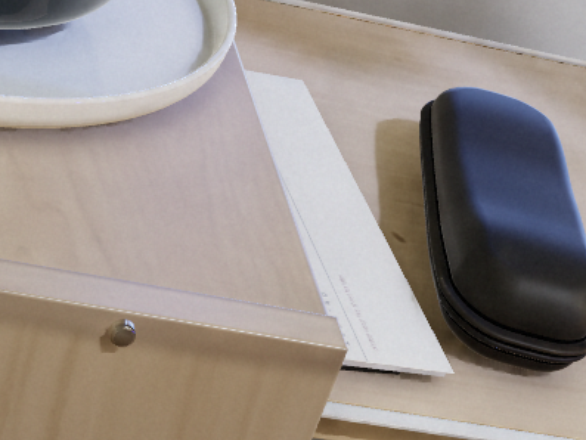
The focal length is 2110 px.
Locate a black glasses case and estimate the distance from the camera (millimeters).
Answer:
(502, 276), 764 millimeters

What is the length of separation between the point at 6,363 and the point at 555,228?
242 mm

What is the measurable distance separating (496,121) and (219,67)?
12.3 centimetres

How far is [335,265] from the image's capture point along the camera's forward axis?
793 millimetres

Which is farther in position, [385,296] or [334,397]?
[385,296]

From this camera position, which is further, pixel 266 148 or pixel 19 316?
pixel 266 148

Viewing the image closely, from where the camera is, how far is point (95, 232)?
0.696 m

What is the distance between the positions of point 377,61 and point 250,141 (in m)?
0.214

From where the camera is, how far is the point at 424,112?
899 millimetres

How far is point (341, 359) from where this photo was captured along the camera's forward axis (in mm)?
681

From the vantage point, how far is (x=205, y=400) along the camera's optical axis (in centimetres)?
68.0

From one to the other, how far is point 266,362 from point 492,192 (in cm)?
17.5

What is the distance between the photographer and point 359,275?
0.792 metres

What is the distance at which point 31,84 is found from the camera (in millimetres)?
764

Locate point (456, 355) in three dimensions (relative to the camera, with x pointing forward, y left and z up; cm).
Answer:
(78.3, -6.1, -5.0)

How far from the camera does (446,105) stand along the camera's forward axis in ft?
2.903

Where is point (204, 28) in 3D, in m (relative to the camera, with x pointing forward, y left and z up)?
(0.856, 0.036, 0.078)

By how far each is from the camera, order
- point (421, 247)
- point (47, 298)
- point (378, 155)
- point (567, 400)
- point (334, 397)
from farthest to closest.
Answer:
1. point (378, 155)
2. point (421, 247)
3. point (567, 400)
4. point (334, 397)
5. point (47, 298)
